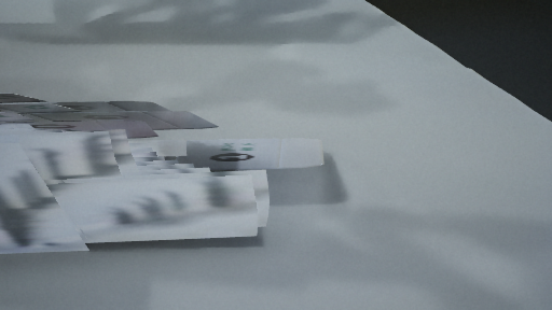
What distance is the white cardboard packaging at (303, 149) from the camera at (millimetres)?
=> 303 millimeters
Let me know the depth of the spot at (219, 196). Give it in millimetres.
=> 228 millimeters
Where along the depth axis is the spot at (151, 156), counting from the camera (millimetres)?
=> 248 millimeters
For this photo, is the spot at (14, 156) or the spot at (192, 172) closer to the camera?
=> The spot at (14, 156)
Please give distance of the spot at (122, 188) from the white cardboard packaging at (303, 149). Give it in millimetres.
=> 92 millimeters
